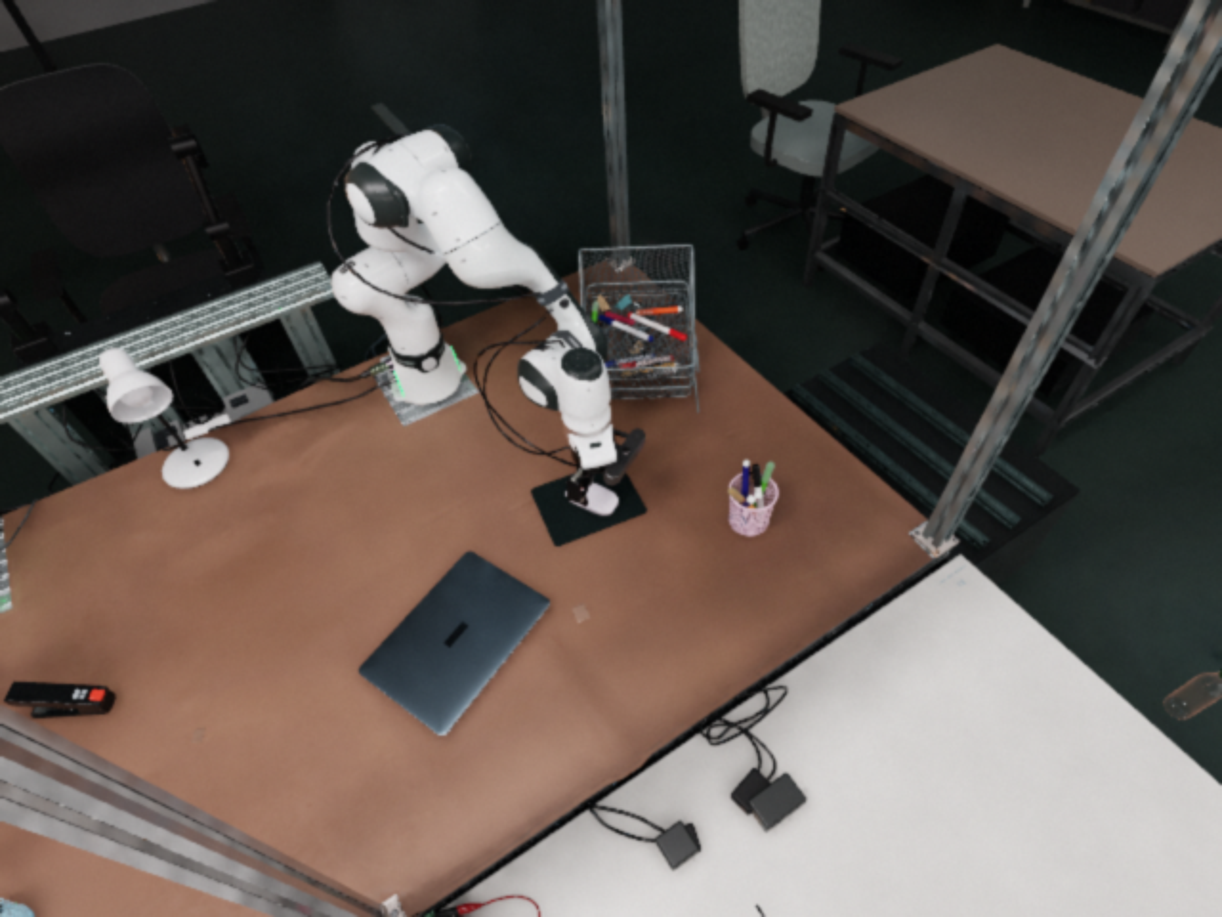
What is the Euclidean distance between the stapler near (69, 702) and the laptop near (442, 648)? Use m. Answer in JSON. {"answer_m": 0.6}
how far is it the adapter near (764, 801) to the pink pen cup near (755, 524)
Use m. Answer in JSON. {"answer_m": 0.5}
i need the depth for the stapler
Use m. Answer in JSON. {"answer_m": 1.2}
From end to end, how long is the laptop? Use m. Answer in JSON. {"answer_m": 0.3}
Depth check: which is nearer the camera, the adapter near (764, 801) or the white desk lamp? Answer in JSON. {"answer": "adapter"}
